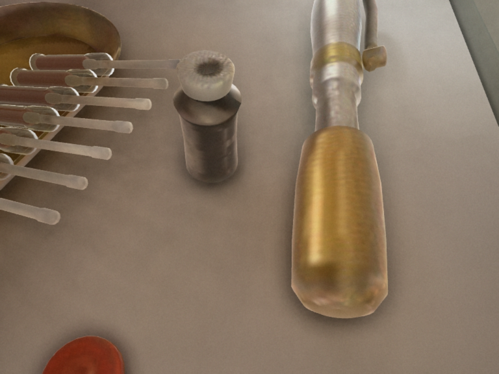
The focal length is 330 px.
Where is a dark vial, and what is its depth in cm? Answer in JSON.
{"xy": [210, 156], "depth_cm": 11.8}
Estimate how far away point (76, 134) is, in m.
0.14
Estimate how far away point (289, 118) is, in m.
0.15
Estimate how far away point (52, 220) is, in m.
0.09
